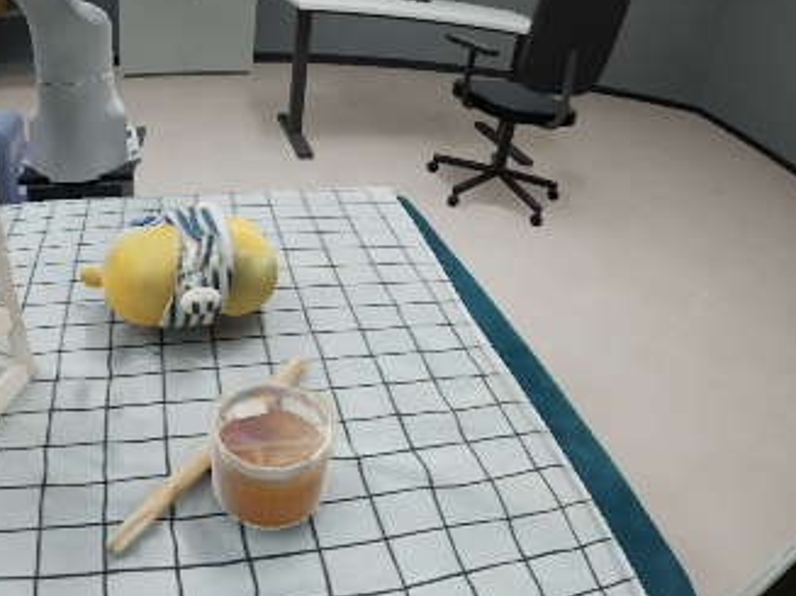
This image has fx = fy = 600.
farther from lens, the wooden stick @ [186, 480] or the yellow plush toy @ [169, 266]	The yellow plush toy.
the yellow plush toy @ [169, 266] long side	154 millimetres.
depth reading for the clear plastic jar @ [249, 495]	373 millimetres.
